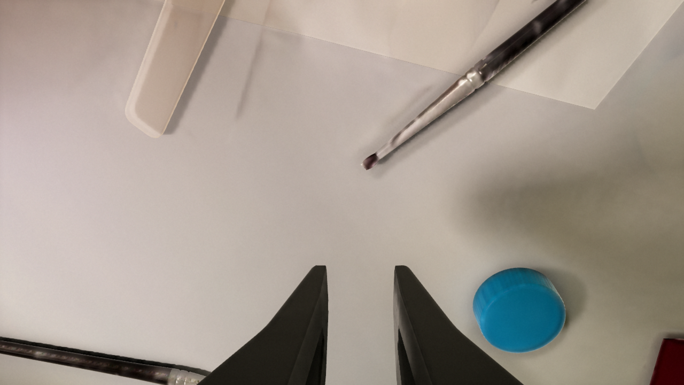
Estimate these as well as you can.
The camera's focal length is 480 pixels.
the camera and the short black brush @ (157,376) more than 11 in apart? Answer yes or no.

no

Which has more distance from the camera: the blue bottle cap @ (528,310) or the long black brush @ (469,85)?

the blue bottle cap

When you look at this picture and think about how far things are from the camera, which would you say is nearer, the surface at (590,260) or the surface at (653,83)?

the surface at (653,83)

